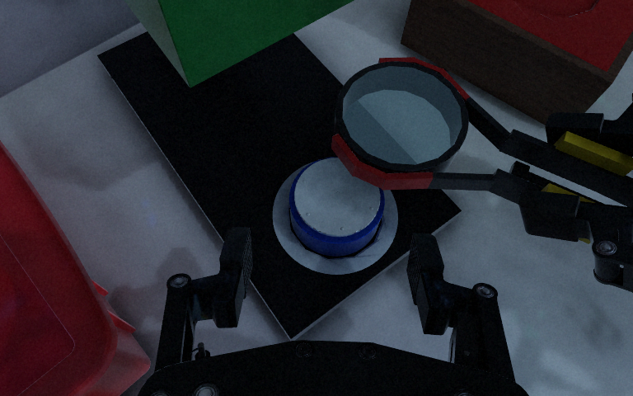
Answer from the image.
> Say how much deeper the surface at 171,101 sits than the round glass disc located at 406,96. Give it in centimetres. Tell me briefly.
Something like 6.2cm.
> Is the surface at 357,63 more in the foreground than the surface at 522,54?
Nope.
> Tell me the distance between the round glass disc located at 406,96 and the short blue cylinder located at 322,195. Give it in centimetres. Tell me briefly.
That's roughly 5.6cm.
